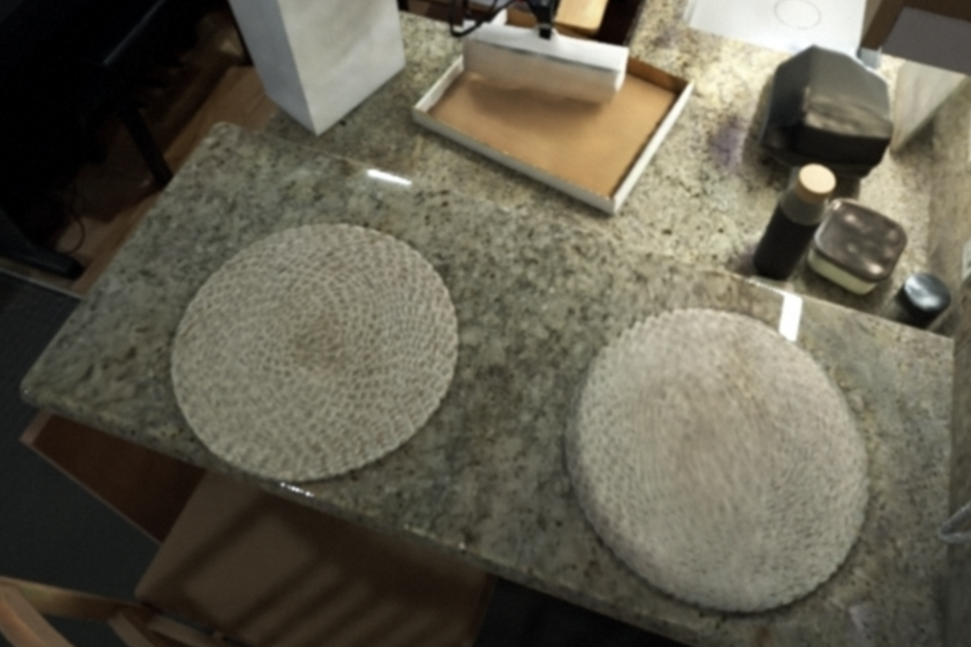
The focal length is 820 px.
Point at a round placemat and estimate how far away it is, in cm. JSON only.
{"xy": [762, 508], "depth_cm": 101.0}
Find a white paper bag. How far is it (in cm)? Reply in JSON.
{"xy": [343, 23], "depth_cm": 136.6}
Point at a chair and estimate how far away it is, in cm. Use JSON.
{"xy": [272, 578], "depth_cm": 122.3}
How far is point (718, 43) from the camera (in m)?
1.667
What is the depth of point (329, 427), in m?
1.044
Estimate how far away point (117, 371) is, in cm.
107.9
